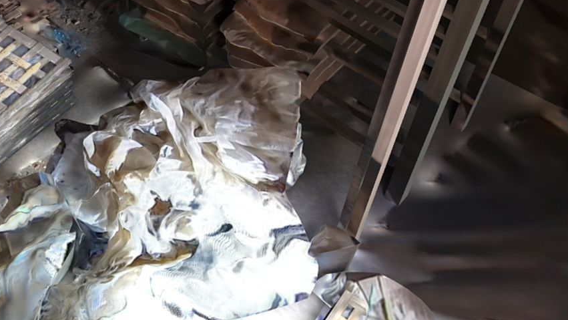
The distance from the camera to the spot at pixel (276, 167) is 8 ft.
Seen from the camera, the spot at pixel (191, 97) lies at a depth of 8 ft.
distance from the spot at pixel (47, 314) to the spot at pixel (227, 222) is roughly 2 ft
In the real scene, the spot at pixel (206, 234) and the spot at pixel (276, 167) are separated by 1 ft, point to point.
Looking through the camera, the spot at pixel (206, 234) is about 8 ft away.
